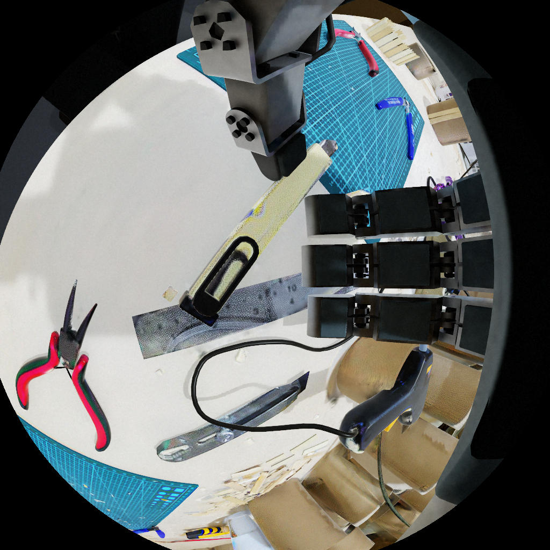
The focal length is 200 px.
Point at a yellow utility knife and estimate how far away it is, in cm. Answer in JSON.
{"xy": [288, 193], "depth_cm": 10.6}
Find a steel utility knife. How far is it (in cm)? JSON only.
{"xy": [243, 416], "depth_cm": 11.9}
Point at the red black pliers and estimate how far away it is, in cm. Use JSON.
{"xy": [72, 340], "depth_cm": 6.6}
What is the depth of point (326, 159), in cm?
11.5
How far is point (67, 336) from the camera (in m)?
0.06
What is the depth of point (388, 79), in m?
0.16
